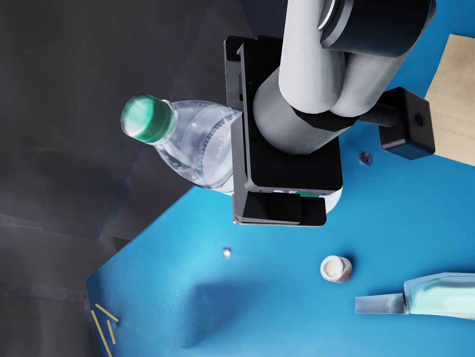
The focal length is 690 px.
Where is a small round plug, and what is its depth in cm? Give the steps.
Position in the image: (343, 269)
Edges: (320, 266), (351, 272)
Apparent span = √((351 − 320)² + (272 − 266)²) = 32 px
Physical span ≈ 2.7 cm
Distance = focal length × physical span ÷ apparent span = 690 × 2.7 ÷ 32 = 58.2 cm
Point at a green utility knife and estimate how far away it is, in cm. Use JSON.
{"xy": [448, 300], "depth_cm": 51.1}
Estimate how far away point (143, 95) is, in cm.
46.8
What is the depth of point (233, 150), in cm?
46.2
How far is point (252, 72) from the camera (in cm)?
45.4
